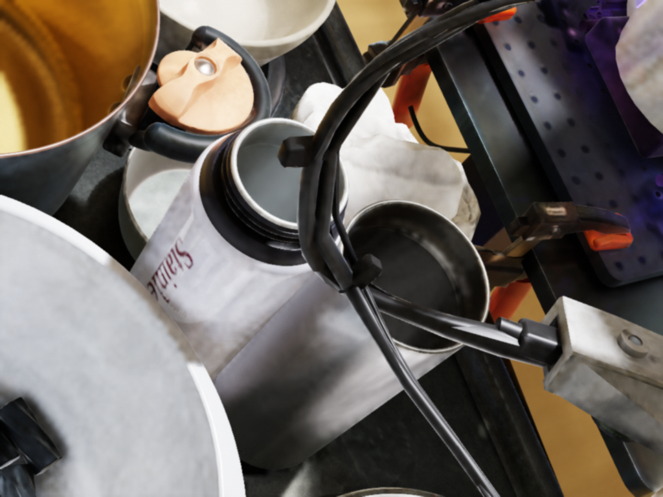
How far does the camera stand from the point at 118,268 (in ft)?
1.69

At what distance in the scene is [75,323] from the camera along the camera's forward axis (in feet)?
1.77

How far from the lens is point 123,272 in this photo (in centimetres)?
51.5

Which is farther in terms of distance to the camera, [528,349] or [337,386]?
[337,386]

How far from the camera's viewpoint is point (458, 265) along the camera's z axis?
541 mm

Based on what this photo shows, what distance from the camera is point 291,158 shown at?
0.36m

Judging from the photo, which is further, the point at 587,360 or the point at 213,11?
the point at 213,11

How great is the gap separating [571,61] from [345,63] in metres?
0.23

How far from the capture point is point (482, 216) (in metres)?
1.00

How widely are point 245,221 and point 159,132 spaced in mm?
100

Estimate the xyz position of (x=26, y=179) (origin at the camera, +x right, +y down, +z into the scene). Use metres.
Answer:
(-0.148, -0.033, 0.536)

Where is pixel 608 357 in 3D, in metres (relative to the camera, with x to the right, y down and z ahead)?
(0.104, 0.041, 0.416)

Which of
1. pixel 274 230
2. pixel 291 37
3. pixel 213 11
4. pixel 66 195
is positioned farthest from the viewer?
pixel 213 11

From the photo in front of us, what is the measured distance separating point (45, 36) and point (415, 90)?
40.2cm

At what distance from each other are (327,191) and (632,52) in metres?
0.60

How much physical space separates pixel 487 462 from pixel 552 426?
1223 mm

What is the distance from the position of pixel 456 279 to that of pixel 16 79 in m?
0.31

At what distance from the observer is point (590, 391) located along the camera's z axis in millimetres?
417

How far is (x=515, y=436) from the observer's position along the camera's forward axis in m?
0.72

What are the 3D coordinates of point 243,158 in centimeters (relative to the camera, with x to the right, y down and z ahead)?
(-4.1, -4.2, 51.4)

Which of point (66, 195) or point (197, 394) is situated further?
point (66, 195)

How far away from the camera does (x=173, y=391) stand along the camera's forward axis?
0.52 m

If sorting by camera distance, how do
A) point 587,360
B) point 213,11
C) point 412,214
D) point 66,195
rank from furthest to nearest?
point 213,11, point 66,195, point 412,214, point 587,360
